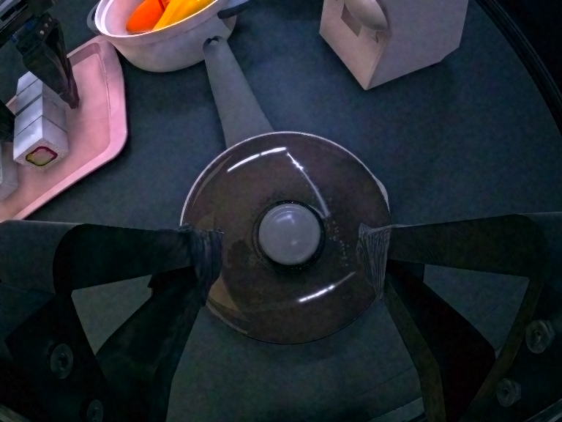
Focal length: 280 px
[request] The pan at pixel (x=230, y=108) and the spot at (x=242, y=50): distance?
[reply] About 8.5 cm.
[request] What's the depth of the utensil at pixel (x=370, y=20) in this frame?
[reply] Somewhere near 11.1 cm.
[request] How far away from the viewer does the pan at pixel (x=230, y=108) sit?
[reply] Roughly 15.7 cm from the viewpoint.
